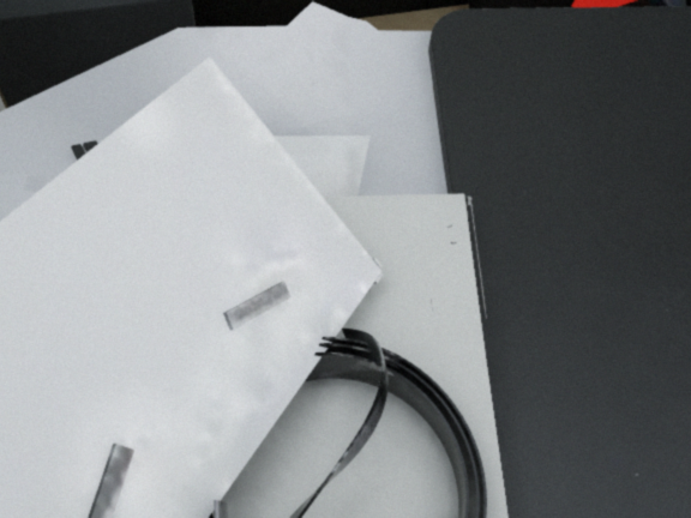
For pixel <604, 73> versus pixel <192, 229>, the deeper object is pixel <604, 73>.
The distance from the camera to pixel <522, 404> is 0.756 meters.
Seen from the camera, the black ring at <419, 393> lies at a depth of 0.625 meters.
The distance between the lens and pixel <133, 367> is 0.517 meters.
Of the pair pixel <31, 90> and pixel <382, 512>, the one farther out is pixel <31, 90>.
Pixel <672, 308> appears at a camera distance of 0.810 meters.
